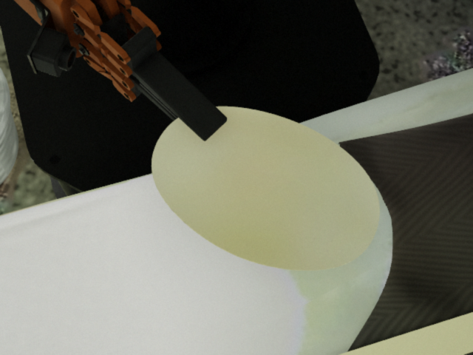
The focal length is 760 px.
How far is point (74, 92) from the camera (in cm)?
98.1
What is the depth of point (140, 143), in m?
0.95
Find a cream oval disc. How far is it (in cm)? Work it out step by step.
Pixel: (253, 210)
Edges: (156, 145), (375, 232)
Apparent size = sqrt((375 - 156)**2 + (232 - 145)**2) = 236 px
Actual size ~ 15.5 cm
Depth = focal length * actual size / apparent size = 760 * 15.5 / 236 = 49.9 cm
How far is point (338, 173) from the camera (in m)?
0.51
